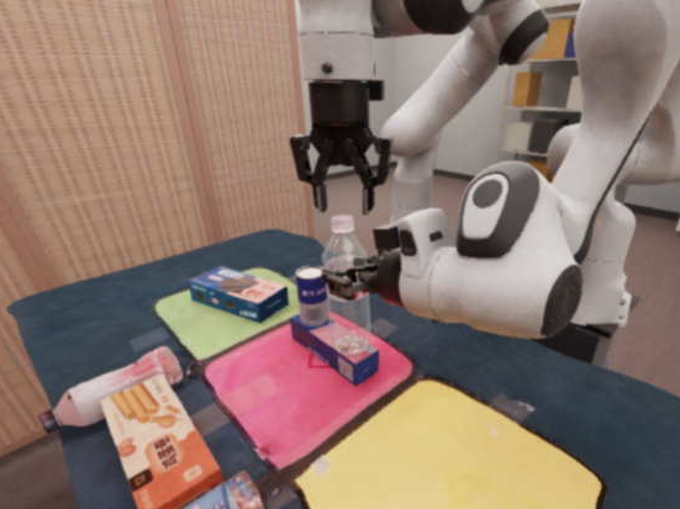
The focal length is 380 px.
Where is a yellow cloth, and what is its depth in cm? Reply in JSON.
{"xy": [506, 481], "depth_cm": 48.2}
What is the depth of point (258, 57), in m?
1.394
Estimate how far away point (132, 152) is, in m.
1.211
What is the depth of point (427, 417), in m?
0.575
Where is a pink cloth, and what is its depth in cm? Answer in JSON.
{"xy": [285, 398], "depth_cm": 60.9}
